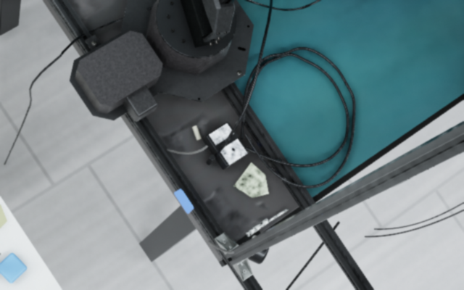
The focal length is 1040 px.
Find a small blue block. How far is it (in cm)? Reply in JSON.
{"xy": [8, 270], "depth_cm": 153.3}
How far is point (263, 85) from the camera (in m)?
1.69
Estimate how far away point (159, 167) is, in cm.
161.9
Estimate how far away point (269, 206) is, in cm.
164.4
